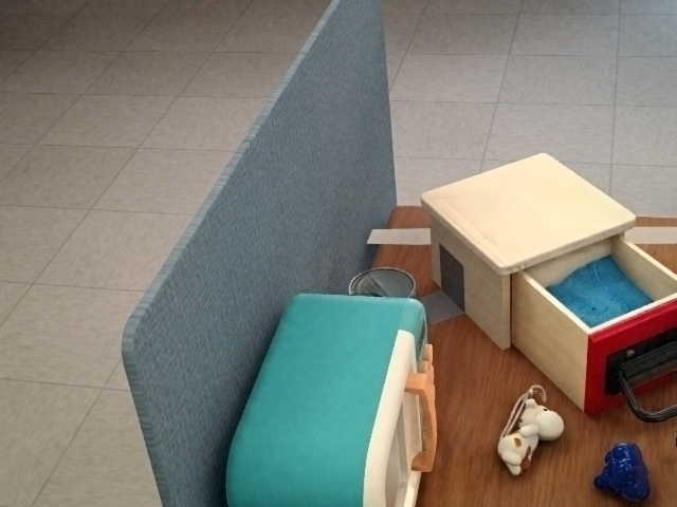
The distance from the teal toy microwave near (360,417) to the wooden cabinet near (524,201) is 37.2 cm.
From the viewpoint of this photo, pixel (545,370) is 95.1 cm away.
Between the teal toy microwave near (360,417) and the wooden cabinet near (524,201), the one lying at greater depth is the wooden cabinet.
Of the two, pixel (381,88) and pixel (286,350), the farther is pixel (381,88).
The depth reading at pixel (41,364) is 209.7 cm.
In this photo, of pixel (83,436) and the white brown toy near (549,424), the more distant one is pixel (83,436).
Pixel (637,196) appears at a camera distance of 239.2 cm.
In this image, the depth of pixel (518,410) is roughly 88.3 cm.
